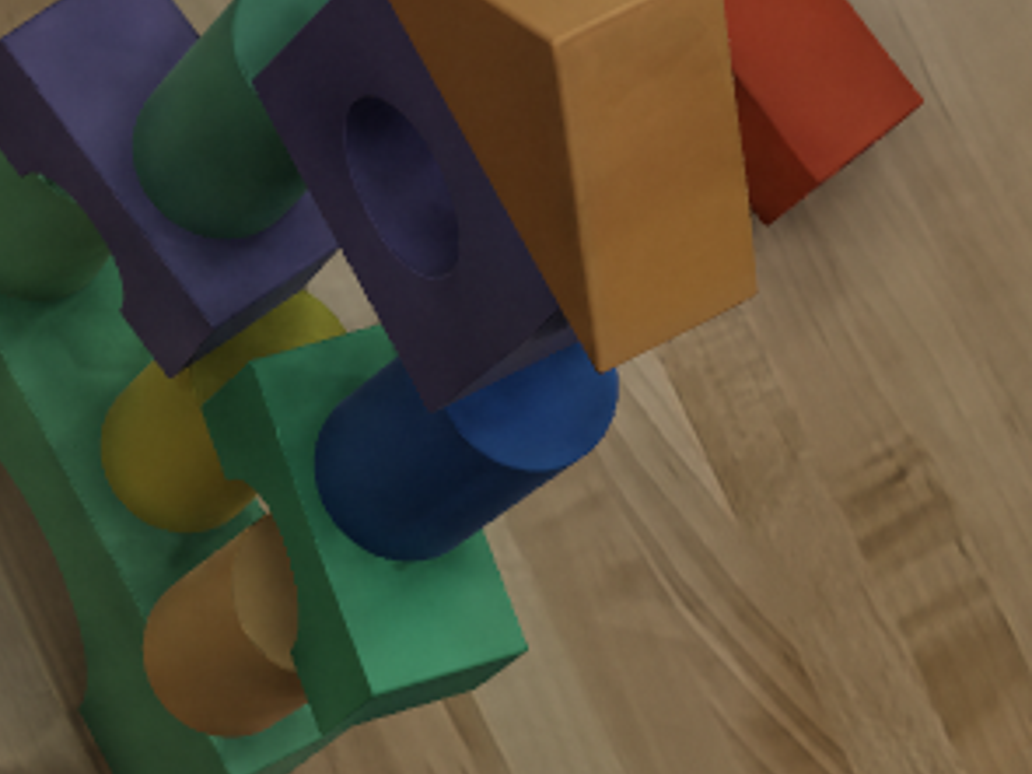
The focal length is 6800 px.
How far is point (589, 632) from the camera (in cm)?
160.6
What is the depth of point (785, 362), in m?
1.636
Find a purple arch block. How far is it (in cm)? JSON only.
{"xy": [47, 68], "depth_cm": 140.7}
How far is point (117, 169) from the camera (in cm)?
140.4
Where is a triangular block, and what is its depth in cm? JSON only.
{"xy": [592, 57], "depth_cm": 122.0}
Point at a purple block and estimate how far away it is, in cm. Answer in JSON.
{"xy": [334, 96], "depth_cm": 130.5}
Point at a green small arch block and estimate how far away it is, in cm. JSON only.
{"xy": [411, 635], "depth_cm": 139.3}
